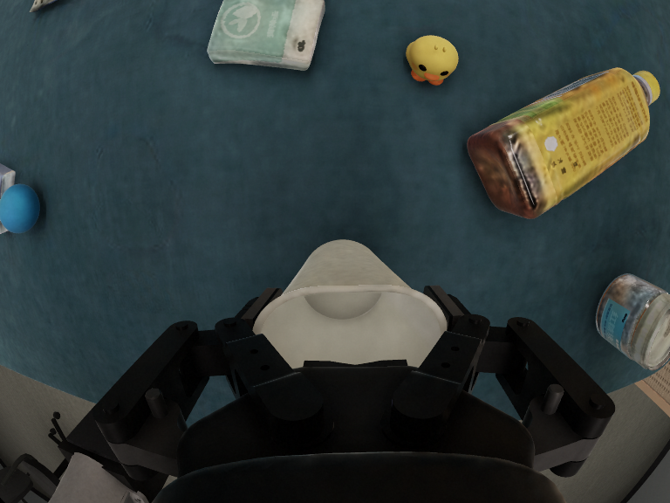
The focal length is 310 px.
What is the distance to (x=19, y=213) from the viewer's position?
0.183m

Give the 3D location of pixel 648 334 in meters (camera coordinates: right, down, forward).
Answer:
(0.259, 0.068, 0.155)

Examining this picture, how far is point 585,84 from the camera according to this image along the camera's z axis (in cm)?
13.5

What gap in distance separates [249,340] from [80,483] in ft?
1.700

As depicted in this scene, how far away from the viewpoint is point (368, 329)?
0.176m

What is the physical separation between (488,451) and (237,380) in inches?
2.84

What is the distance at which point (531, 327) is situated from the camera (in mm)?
95

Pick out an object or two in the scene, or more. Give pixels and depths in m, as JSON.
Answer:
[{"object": "blue ball", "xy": [12, 215], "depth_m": 0.177}, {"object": "yellow drink bottle", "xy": [529, 176], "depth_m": 0.147}, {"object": "yellow toy duck", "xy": [430, 63], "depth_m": 0.164}]

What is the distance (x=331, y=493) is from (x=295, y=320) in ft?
0.467

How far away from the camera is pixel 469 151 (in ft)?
0.624

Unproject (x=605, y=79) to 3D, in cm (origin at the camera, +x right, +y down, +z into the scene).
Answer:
(18.2, -11.6, 12.8)

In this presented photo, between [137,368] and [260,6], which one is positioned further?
[260,6]

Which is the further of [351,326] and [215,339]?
[351,326]

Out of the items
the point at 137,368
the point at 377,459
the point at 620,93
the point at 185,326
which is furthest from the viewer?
the point at 620,93

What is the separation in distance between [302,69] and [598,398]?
227 mm

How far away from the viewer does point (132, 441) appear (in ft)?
0.186

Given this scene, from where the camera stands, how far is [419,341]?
0.135 metres

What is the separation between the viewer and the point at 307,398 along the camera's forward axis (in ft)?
0.197
